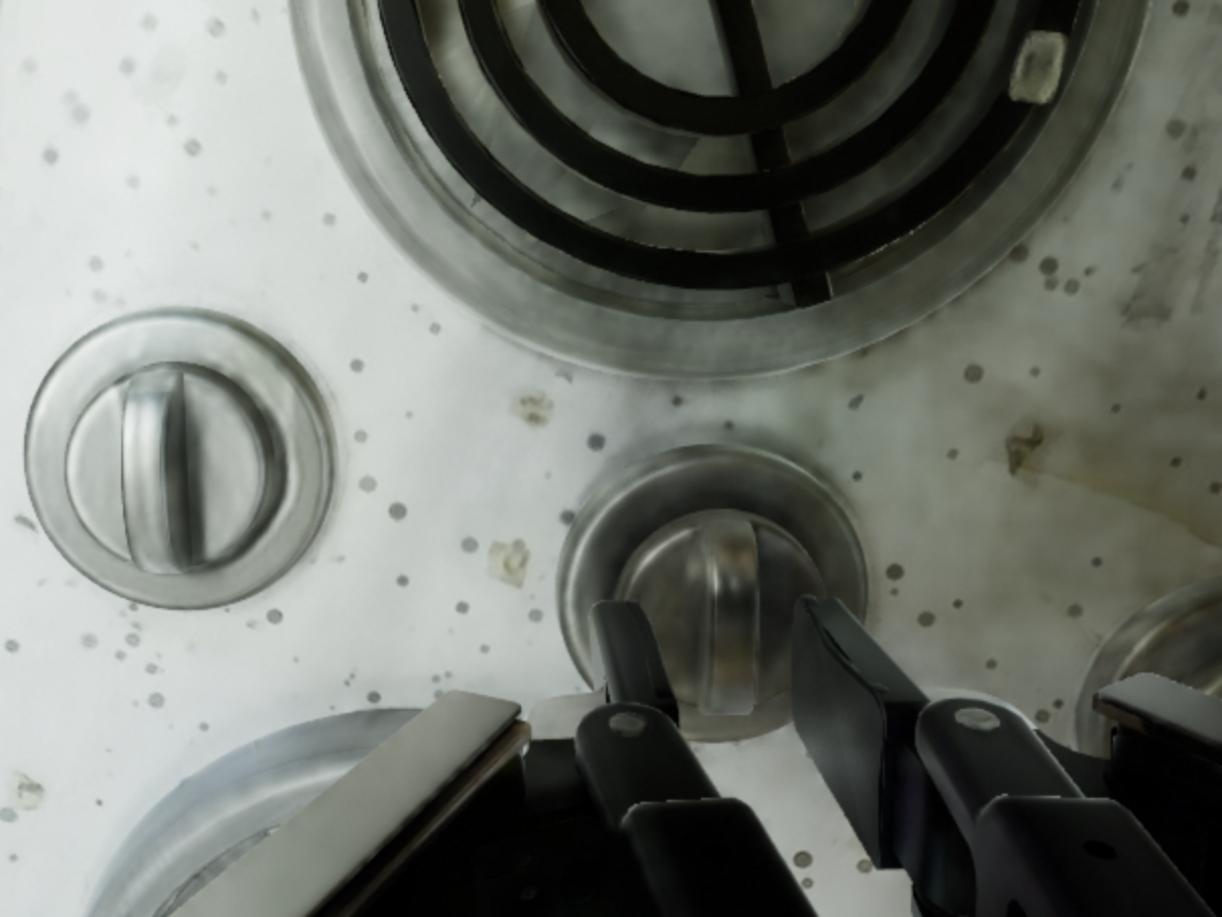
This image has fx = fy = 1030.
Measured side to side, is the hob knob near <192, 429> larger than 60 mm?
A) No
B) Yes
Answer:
A
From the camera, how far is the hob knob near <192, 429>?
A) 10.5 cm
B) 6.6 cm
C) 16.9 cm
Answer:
C
